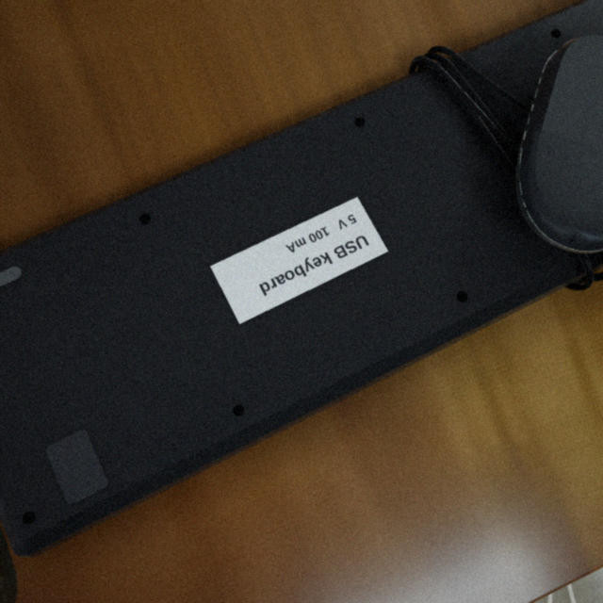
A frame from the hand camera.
please estimate depth for the surface at (539, 130)
Tell me briefly. The camera is 286 mm from the surface at (539, 130).
Estimate how far from the lens the surface at (226, 210) is. Tell me briefly. Depth: 306 mm.
What depth does the camera see the surface at (488, 187) at? Tell me briefly. Maybe 314 mm.
Need depth of the surface at (466, 119) from the camera. Tell me briefly. Depth: 323 mm.
what is distance of the surface at (172, 198) to the camera
Tell me briefly. 306 mm, roughly.
How far from the camera would you say the surface at (57, 241) is? Tell me briefly. 298 mm or so.
Range to the surface at (476, 187)? Tell me briefly. It's about 314 mm away.
distance from the surface at (226, 210) to the surface at (476, 187)? Tell me briefly. Approximately 119 mm.
